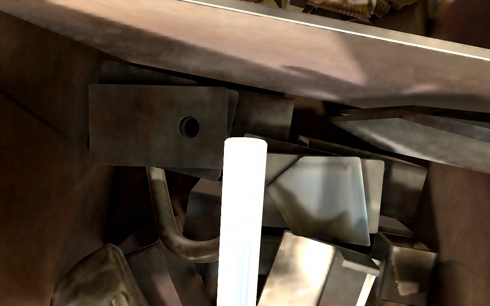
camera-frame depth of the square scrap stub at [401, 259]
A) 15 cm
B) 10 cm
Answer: A) 15 cm
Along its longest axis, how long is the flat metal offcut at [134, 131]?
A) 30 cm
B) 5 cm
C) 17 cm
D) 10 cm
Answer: B) 5 cm
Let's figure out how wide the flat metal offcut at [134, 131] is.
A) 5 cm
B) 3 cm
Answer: B) 3 cm
